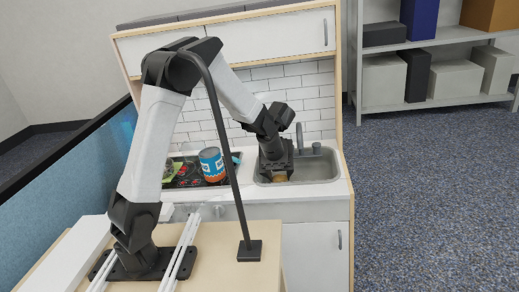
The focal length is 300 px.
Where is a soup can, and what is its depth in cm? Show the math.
Pixel: (205, 155)
Endpoints: (207, 147), (216, 181)
Span in the image = √((216 − 207)² + (181 − 147)²) = 35 px
Physical span ≈ 10.3 cm
Distance = focal length × physical span ÷ span in the image = 300 × 10.3 ÷ 35 = 88.3 cm
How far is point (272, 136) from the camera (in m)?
0.729
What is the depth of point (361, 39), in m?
1.844
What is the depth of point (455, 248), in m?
1.157
